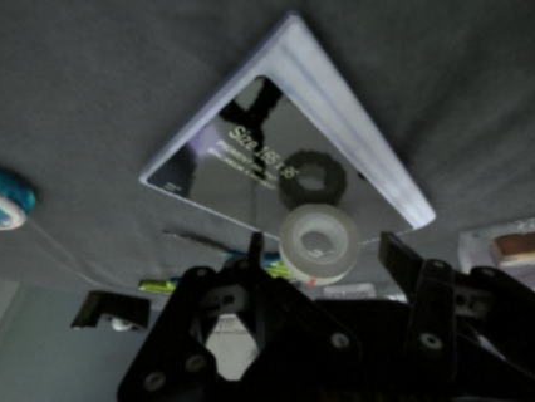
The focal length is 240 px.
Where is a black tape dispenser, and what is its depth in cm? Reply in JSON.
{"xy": [123, 307], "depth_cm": 50.2}
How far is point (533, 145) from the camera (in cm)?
14.5
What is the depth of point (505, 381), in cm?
6.2
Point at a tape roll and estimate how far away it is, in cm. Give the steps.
Position in the image: (293, 248)
Edge pixels: (288, 214), (347, 272)
Apparent size = √((347 − 288)² + (272 − 214)²) = 83 px
Physical size ≈ 5.2 cm
Depth = focal length × physical size ÷ apparent size = 240 × 5.2 ÷ 83 = 15.0 cm
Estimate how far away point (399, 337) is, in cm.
7.5
